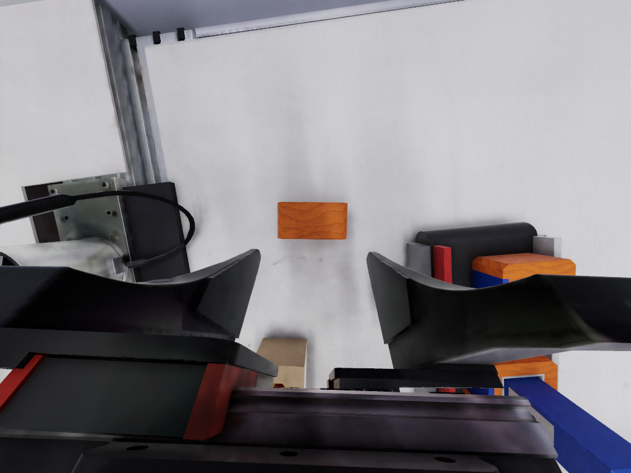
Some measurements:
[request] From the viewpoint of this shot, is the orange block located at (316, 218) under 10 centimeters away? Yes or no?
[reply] no
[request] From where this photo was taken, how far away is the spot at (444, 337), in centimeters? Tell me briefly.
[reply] About 6.3 centimeters.
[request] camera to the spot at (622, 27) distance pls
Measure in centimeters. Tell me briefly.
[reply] 19.6 centimeters, roughly.
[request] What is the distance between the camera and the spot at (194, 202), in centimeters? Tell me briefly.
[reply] Close to 22.0 centimeters.
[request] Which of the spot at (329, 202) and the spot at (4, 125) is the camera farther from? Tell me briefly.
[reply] The spot at (4, 125) is the more distant one.
